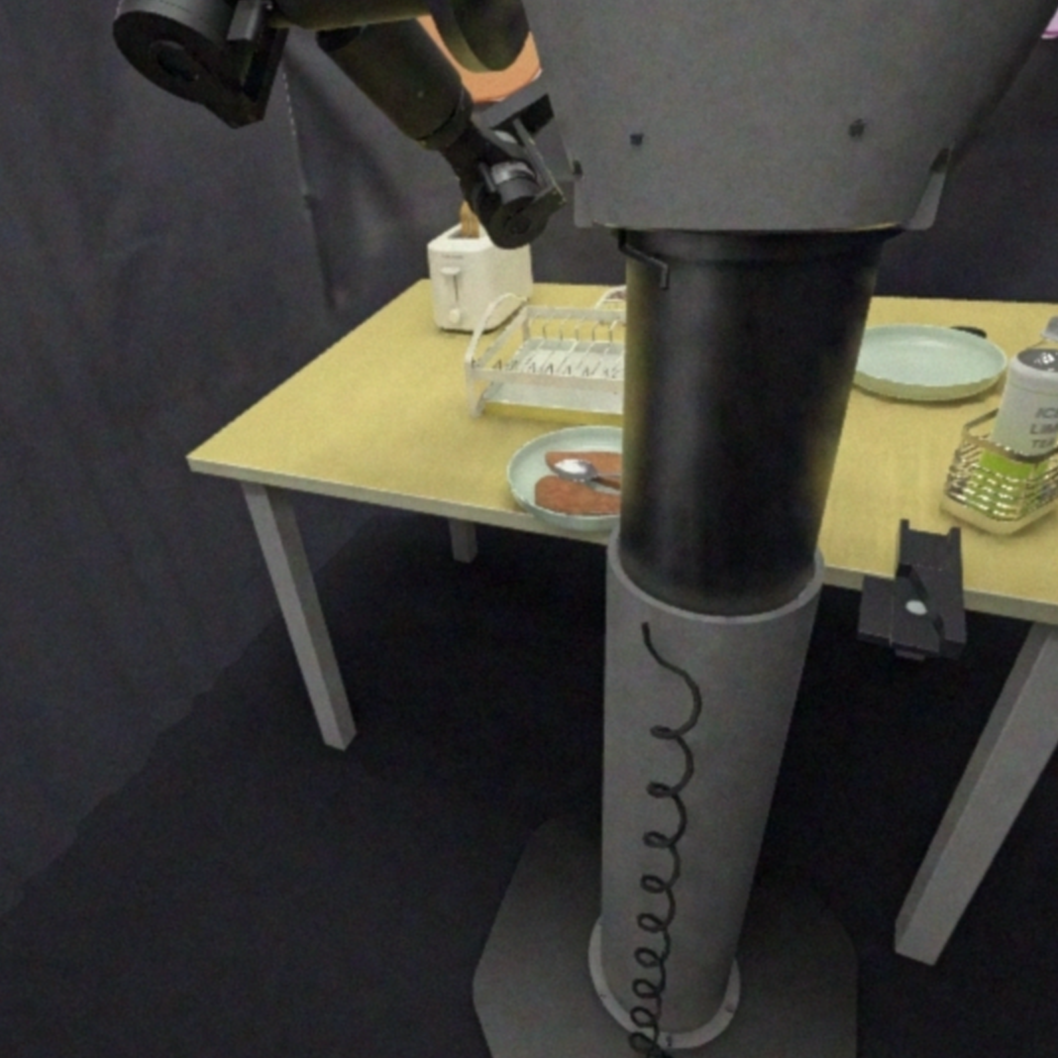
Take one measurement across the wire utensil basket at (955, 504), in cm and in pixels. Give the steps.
Physical span ≈ 11.2 cm
Opposite edges: (955, 453), (1057, 499)
Span in pixels = √((1057 - 955)² + (499 - 453)²) = 112 px
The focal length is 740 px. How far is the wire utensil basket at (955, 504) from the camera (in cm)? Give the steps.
Depth = focal length × physical span / span in pixels = 740 × 11.2 / 112 = 74.0 cm
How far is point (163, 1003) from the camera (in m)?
1.18
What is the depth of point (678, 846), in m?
0.76
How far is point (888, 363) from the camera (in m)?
1.07
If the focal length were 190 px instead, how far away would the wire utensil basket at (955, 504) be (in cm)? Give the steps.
Depth = focal length × physical span / span in pixels = 190 × 11.2 / 112 = 19.0 cm
